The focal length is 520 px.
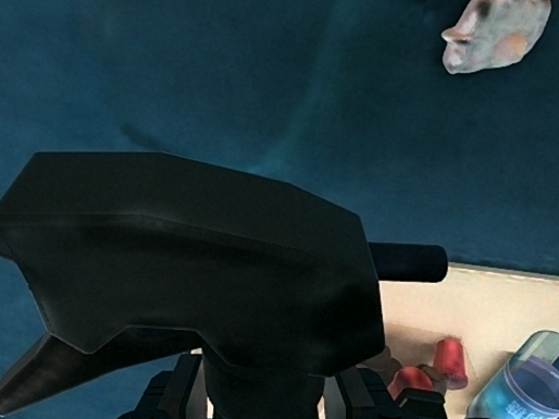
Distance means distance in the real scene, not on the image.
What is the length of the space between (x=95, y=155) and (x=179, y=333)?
40 millimetres

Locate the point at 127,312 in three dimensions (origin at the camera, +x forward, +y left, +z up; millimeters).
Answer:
(95, 28, -19)

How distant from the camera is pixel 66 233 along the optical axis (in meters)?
0.085

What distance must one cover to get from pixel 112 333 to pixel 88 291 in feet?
0.037

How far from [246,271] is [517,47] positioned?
0.723ft

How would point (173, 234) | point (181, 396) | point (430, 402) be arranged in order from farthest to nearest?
point (430, 402) > point (181, 396) > point (173, 234)

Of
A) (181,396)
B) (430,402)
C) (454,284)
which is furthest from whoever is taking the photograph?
(454,284)

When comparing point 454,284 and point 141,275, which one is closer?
point 141,275

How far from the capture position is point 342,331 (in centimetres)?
10.0

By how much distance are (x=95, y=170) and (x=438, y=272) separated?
0.069 metres

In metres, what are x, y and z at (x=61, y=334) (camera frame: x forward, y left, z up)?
(0.098, 0.042, -0.024)

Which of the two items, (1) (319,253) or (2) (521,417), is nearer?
(1) (319,253)

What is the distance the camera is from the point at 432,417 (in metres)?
0.328

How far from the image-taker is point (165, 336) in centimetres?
10.8

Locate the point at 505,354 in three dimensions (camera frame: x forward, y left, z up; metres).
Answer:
(0.430, -0.183, -0.118)

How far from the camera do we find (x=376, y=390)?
133 mm

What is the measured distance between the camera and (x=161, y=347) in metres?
0.109

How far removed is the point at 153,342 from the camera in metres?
0.109

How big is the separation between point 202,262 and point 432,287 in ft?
1.051

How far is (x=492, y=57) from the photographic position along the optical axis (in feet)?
0.873

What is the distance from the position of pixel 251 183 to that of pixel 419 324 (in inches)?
13.23

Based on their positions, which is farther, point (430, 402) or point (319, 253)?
point (430, 402)

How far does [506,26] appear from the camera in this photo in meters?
0.255
